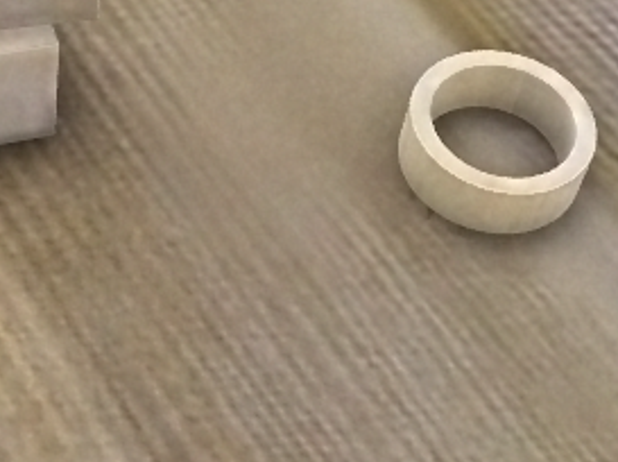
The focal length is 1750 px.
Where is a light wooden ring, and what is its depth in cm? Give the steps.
Position in the image: (447, 180)
Edge pixels: (407, 112), (586, 172)
Span in the image = sqrt((586 - 407)^2 + (172 - 112)^2) = 189 px
Real span: about 4.1 cm
Depth = focal length * real span / span in the image = 1750 * 4.1 / 189 = 38.0 cm
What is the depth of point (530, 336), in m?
0.37
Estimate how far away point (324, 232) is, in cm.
38.2
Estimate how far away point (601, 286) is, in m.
0.38
